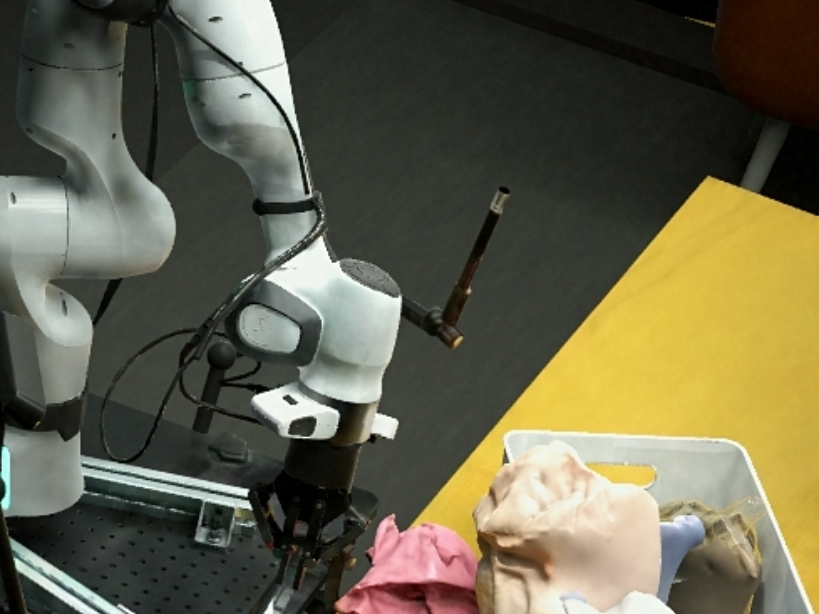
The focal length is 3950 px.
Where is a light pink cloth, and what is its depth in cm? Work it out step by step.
Pixel: (607, 532)
Opposite edges: (476, 573), (659, 573)
Span in pixels = 659 - 476 = 183 px
Physical span: about 20.0 cm
Depth = focal length * physical span / span in pixels = 3950 * 20.0 / 183 = 431.7 cm
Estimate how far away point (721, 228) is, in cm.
531.9
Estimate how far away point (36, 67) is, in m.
4.154
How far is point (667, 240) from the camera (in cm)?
527.0
